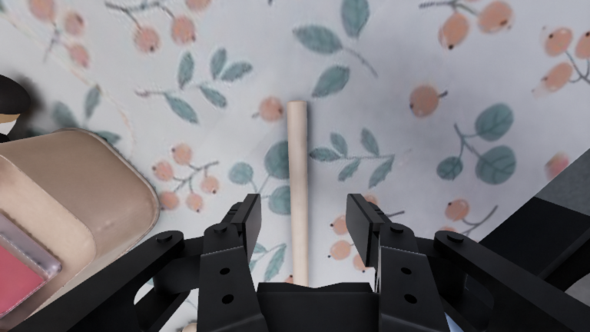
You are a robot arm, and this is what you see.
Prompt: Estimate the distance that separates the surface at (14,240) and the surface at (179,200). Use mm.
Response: Roughly 102 mm

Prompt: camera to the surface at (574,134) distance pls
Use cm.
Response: Roughly 18.6 cm

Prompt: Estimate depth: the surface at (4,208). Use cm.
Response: Roughly 15.1 cm

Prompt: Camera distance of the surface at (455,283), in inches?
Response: Roughly 2.9 in

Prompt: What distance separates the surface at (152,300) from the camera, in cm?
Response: Roughly 7.5 cm

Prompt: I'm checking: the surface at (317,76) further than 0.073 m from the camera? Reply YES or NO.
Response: YES

